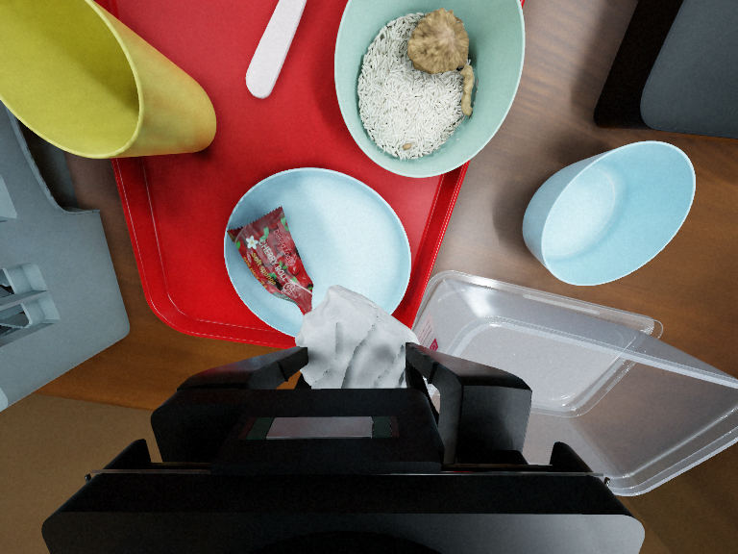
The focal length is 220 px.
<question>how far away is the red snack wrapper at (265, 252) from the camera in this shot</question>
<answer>223 millimetres</answer>
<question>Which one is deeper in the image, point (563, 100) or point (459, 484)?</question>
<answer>point (563, 100)</answer>
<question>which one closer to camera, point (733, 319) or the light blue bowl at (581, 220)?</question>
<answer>the light blue bowl at (581, 220)</answer>
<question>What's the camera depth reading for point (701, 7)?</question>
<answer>166 millimetres</answer>
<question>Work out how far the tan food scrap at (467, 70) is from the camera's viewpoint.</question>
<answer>164 millimetres</answer>
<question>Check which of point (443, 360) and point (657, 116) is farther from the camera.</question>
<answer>point (657, 116)</answer>
